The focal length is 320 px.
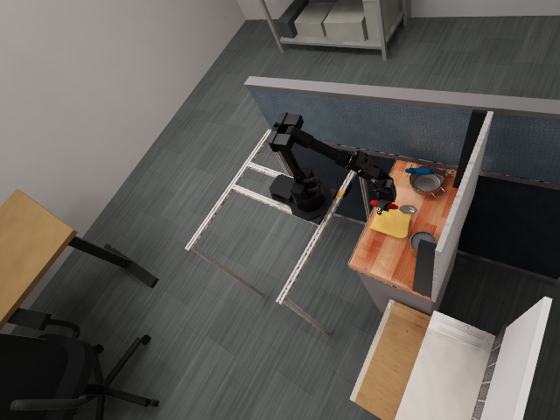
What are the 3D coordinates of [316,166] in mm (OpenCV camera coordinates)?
(170, -201, 1492)

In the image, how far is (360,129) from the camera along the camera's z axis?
3.531 ft

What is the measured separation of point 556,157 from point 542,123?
13.0cm

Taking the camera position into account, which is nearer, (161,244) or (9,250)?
(9,250)

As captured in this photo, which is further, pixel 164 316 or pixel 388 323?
pixel 164 316

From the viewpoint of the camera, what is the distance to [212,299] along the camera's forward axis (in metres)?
2.020

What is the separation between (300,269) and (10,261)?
1.597 metres

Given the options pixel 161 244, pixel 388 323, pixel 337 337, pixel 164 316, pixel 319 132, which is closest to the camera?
pixel 388 323

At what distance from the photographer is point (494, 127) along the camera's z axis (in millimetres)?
800

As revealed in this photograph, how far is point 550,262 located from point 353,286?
0.864 meters

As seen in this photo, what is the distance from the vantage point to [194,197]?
2506 mm

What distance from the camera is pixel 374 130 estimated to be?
1045 millimetres

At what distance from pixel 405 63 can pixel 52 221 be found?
2482 mm

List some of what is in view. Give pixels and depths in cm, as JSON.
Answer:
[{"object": "pot", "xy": [428, 187], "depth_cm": 102.7}]

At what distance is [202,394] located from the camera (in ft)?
5.793

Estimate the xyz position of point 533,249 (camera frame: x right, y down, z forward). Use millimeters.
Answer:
(1002, 158, 1225)

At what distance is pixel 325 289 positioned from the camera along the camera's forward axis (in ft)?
5.819

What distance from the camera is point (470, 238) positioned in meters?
1.387
